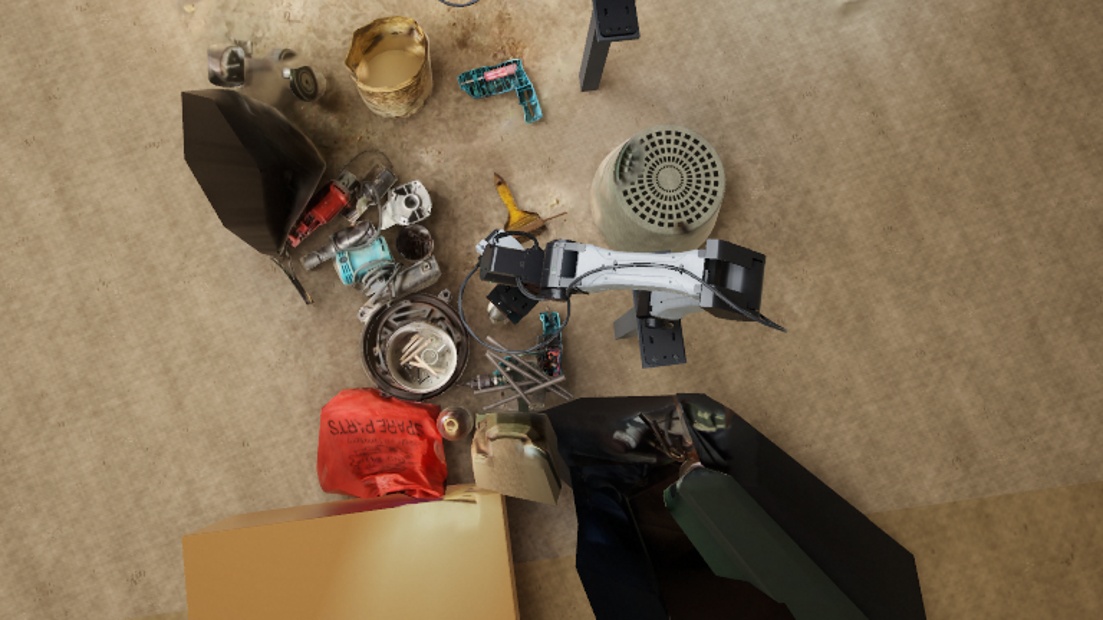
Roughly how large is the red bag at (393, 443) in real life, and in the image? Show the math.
Physical size ≈ 28.2 cm
Opposite edges: (318, 443), (441, 443)
Size in the image = 441 - 318 = 123 px
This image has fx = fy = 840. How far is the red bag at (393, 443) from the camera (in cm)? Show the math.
Distance from the camera = focal length · physical size / size in the image = 840 · 28.2 / 123 = 192.6 cm
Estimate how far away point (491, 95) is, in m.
2.055
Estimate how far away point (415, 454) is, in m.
1.846
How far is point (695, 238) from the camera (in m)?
1.950
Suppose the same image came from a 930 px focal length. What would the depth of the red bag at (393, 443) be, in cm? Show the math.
Distance from the camera = focal length · physical size / size in the image = 930 · 28.2 / 123 = 213.2 cm
